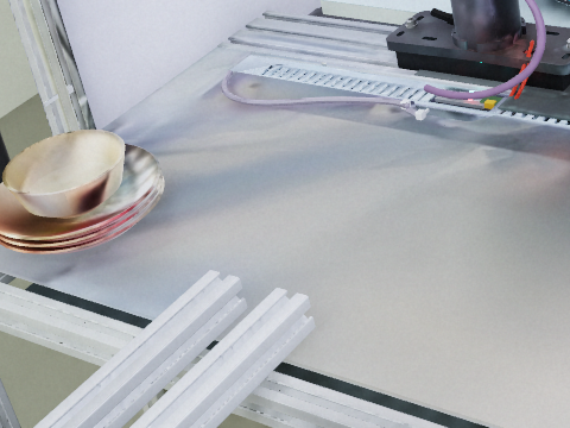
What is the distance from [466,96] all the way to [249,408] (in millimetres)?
360

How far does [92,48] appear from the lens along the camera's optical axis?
1335 mm

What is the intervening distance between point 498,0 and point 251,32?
0.329 meters

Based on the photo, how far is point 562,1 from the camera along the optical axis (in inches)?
53.32

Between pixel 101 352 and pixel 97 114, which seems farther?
pixel 97 114

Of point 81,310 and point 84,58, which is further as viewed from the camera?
point 84,58

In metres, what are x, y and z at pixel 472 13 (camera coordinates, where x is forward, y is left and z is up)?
(1.258, -0.170, 0.182)

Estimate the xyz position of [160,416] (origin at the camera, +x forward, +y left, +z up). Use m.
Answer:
(0.922, 0.082, -0.134)

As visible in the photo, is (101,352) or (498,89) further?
(498,89)

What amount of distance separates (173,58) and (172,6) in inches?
2.12

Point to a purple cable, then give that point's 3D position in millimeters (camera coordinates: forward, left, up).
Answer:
(377, 101), at (1289, -86, 104)

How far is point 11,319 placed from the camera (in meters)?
1.159

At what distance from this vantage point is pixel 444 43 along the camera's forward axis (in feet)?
4.282

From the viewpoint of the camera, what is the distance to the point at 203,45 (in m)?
1.458

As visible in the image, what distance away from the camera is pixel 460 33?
1284 millimetres

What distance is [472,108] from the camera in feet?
4.114

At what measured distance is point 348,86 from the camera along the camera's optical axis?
4.400 ft
